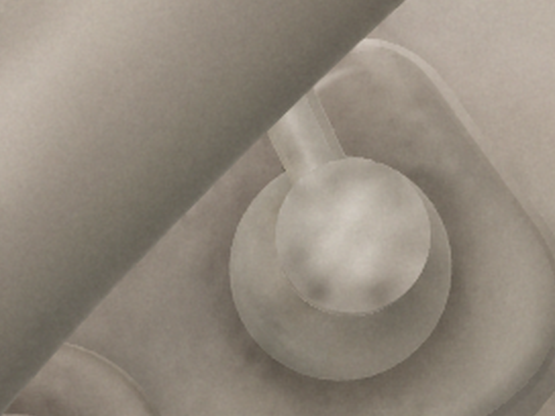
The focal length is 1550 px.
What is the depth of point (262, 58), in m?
0.068
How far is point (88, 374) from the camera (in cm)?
20.4
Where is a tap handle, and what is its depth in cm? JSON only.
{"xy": [378, 241], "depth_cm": 17.0}
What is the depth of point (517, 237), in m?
0.216
